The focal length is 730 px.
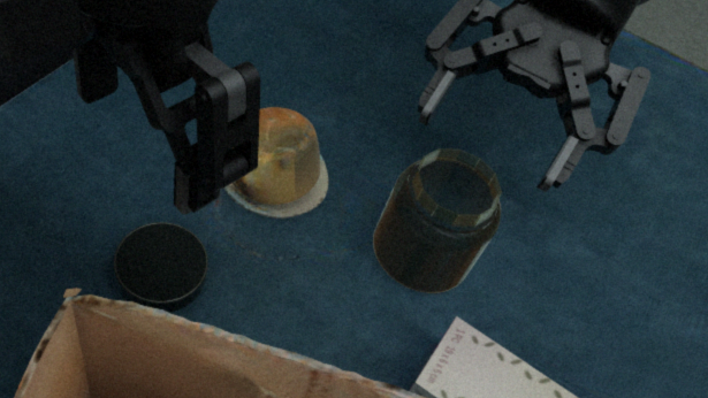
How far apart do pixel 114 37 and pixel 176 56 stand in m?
0.049

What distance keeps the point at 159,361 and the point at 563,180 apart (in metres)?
0.288

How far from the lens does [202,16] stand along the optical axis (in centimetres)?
28.3

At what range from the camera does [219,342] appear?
34.0 cm

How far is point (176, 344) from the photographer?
0.351 meters

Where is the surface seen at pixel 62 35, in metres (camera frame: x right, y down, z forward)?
(-0.095, -0.053, 0.226)

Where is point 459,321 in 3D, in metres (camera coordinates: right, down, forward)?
(0.070, 0.082, 0.509)

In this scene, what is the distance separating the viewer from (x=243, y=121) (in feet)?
0.979

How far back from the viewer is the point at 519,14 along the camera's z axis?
0.524 meters

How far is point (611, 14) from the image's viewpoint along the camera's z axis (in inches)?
19.83

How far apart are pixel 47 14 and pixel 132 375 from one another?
0.231 meters

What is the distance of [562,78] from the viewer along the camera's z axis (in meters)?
0.512

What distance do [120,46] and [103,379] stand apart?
7.74 inches

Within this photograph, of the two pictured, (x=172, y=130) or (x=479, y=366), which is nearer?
(x=172, y=130)

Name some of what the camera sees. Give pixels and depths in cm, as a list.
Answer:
- jar (454, 200): 59.3 cm

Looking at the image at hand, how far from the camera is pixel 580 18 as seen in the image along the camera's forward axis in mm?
515
